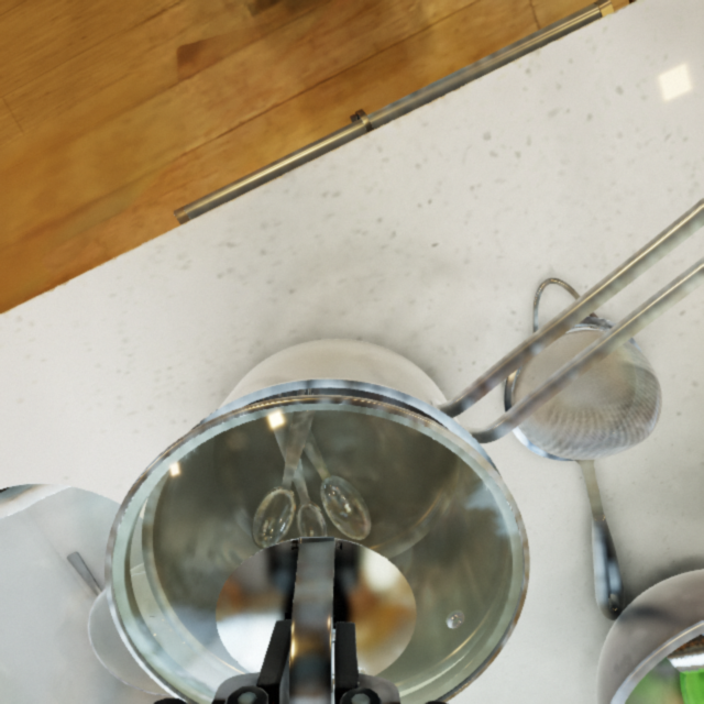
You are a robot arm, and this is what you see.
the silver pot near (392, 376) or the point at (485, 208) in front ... silver pot near (392, 376)
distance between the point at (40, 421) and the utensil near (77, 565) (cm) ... 37.6
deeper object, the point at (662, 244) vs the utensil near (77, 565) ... utensil near (77, 565)
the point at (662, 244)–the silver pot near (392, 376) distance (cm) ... 12.2
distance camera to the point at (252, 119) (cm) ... 110.6
